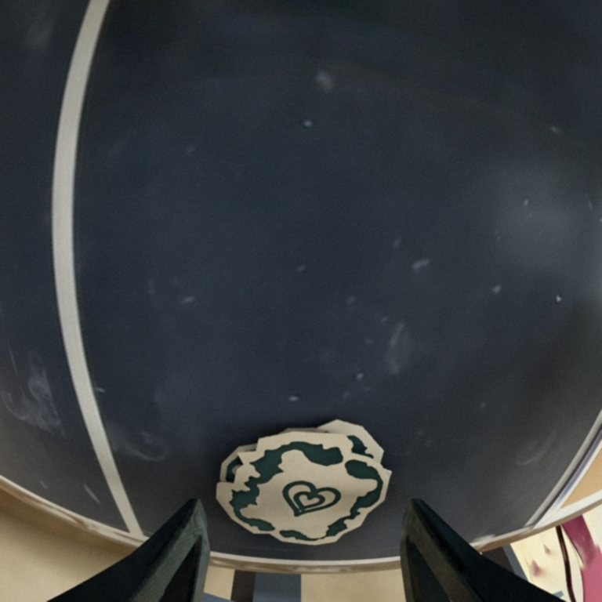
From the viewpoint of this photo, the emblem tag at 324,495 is 3.6 inches away.
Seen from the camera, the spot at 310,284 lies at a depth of 3.0 inches.
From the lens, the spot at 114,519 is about 4.3 inches away.
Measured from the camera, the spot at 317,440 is 3.3 inches away.
